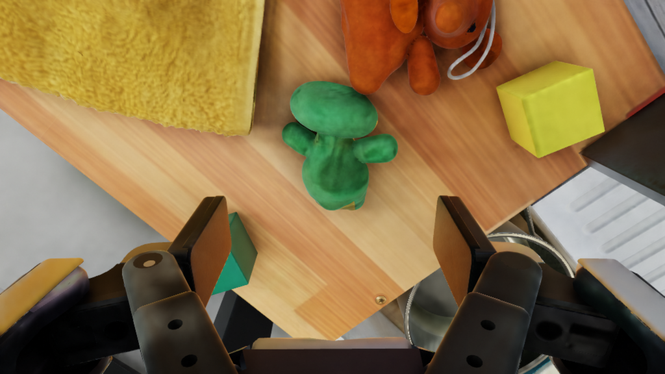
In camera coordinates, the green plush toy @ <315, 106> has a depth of 17.0cm.
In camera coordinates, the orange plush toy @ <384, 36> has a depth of 15.6cm.
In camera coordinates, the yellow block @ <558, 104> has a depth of 16.5cm.
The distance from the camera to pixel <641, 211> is 21.9cm.
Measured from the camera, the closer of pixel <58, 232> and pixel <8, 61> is pixel <8, 61>.
